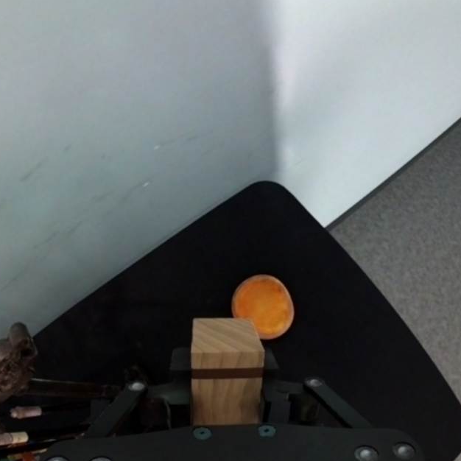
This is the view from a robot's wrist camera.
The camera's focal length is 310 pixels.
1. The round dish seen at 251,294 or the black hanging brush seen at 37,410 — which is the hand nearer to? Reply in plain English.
It would be the black hanging brush.
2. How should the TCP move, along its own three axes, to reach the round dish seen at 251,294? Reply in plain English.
It's 73 millimeters right, 78 millimeters down and 362 millimeters forward in the gripper's frame.
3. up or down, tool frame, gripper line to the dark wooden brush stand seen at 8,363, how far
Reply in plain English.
Target offset 13 millimeters down.
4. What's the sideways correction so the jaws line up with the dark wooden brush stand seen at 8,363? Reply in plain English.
My estimate is 113 millimeters left.
